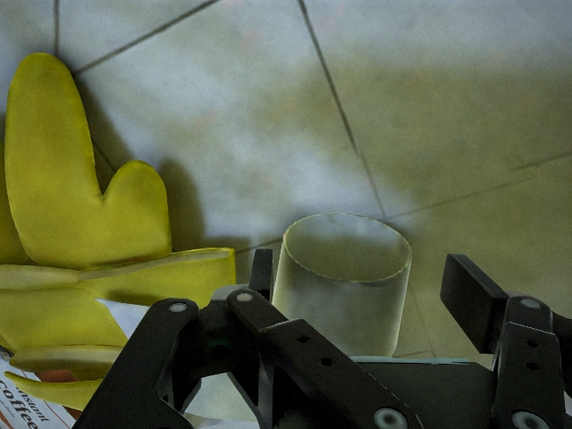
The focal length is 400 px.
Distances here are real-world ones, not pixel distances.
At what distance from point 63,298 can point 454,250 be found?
0.610 feet

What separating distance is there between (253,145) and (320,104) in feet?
0.113

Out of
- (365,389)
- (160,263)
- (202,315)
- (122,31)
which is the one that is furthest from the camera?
(160,263)

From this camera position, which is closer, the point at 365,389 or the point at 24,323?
the point at 365,389

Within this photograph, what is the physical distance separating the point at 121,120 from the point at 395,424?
0.159m

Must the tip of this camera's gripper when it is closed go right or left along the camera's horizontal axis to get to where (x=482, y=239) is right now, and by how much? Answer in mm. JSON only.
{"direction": "right", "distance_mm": 66}

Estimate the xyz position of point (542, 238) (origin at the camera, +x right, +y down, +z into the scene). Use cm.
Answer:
(12.2, 1.1, 19.0)

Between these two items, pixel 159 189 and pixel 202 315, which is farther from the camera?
pixel 159 189

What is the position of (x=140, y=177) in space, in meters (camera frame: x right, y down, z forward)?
(-0.058, -0.015, 0.159)

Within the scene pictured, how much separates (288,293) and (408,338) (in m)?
0.109

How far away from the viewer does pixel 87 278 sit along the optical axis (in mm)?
168

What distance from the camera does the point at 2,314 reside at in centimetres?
18.7

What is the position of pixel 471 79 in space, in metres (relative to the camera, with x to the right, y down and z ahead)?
(0.071, -0.052, 0.152)

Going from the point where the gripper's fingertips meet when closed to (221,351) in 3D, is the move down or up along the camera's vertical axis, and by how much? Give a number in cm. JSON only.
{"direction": "down", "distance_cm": 1.8}

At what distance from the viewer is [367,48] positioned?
0.150 meters

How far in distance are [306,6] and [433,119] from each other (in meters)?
0.066

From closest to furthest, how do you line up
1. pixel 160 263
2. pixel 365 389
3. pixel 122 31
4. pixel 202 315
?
pixel 365 389, pixel 202 315, pixel 122 31, pixel 160 263

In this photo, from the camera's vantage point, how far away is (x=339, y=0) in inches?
5.57

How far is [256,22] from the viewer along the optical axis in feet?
0.485

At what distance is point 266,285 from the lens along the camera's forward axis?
0.427 ft

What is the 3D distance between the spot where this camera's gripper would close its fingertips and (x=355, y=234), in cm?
2.6

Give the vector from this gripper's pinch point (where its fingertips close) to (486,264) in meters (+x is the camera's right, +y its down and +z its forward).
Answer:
(0.072, 0.003, 0.029)

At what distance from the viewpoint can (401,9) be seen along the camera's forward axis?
141 mm

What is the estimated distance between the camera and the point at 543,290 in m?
0.208

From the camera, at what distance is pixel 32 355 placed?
0.206 metres

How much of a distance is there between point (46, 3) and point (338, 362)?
16.3 cm

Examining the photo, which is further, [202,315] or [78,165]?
[78,165]
